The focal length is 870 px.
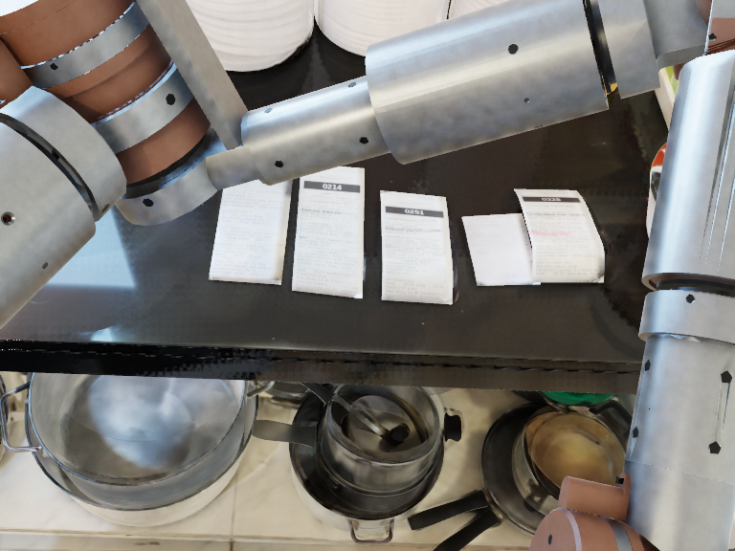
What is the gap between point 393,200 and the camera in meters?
1.04

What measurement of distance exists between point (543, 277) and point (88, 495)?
1.02 meters

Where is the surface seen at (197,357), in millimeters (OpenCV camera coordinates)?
(-182, 88, 936)

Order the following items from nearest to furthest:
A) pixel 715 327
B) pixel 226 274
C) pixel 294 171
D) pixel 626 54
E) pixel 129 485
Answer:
pixel 715 327, pixel 626 54, pixel 294 171, pixel 226 274, pixel 129 485

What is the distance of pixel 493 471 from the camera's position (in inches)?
68.83

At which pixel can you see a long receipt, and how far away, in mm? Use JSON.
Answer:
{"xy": [332, 239], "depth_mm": 1001}

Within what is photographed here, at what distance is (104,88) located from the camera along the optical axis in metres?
0.49

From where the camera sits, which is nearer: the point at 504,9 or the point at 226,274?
the point at 504,9

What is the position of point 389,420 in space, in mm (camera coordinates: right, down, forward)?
(41, 278, 1679)

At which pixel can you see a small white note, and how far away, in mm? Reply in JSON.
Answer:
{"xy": [511, 256], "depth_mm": 1005}

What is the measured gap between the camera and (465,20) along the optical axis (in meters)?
0.48

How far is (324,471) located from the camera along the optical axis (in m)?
1.63

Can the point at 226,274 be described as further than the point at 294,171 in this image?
Yes

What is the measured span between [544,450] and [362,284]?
2.919ft

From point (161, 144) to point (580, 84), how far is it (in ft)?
0.79

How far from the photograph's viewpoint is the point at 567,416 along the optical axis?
5.627 feet

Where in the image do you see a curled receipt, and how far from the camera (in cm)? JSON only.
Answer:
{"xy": [555, 253], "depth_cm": 98.5}

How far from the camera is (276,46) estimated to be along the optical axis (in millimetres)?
1125

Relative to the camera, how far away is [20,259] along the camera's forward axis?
45.4 centimetres

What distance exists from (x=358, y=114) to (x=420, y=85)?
0.150 feet
